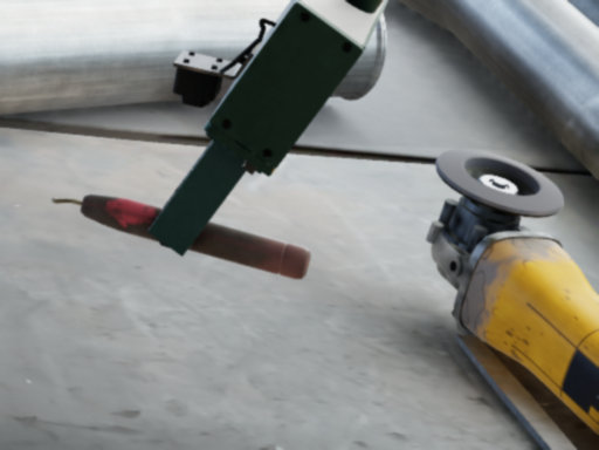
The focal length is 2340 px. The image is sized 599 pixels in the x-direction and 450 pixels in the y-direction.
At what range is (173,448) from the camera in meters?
1.363

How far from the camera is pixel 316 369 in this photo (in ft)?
4.982

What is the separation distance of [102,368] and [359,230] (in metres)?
0.390

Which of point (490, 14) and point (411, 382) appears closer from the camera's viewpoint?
point (411, 382)

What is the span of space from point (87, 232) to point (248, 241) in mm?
337

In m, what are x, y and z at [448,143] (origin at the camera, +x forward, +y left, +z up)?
(2.034, -0.130, 0.071)

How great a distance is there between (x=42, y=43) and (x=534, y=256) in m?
0.438

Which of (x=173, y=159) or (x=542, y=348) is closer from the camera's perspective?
(x=542, y=348)

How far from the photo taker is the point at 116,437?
135.9 cm

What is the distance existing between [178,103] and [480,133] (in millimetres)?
291

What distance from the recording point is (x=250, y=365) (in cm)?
150.0

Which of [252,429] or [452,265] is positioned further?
[452,265]

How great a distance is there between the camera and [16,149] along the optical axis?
1767 millimetres

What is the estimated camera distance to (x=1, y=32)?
1.756 metres

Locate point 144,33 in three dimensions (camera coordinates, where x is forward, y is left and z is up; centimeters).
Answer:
(186.2, 12.3, 15.2)

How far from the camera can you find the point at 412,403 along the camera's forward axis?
1506 mm

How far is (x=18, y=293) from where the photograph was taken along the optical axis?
1517mm
